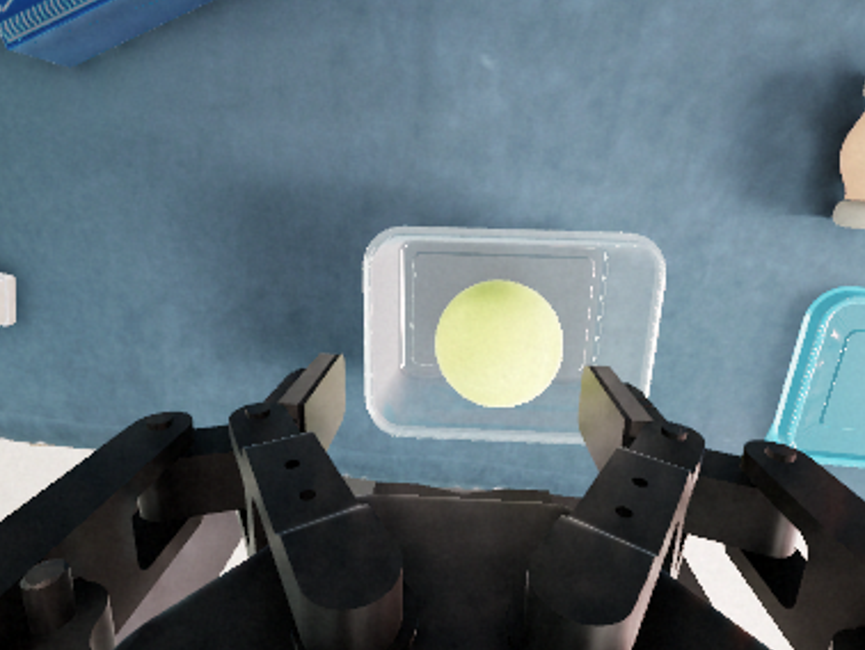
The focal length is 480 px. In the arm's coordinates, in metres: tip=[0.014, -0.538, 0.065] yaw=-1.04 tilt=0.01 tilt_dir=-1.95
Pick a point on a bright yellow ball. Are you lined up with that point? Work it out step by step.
Bright yellow ball: pixel (477, 342)
Spot straight below the gripper: (460, 316)
Offset right in the image ≈ 0.007 m
Offset up in the image ≈ -0.009 m
Image right, in the arm's axes = (cos(yaw), sin(yaw)) = (cos(-1.04), sin(-1.04)) = (0.506, -0.862)
Image up, in the arm's axes = (-sin(yaw), cos(yaw)) = (0.862, 0.506)
Move = offset right * image right + offset up * image up = 0.007 * (0.506, -0.862) + (-0.009) * (0.862, 0.506) = (-0.004, -0.011) m
Target = tip + move = (0.014, -0.538) + (-0.004, -0.011) = (0.010, -0.549) m
Length of the move = sqrt((-0.004)^2 + (-0.011)^2) = 0.012 m
Lined up (within 0.02 m)? 0.012 < 0.02, so yes
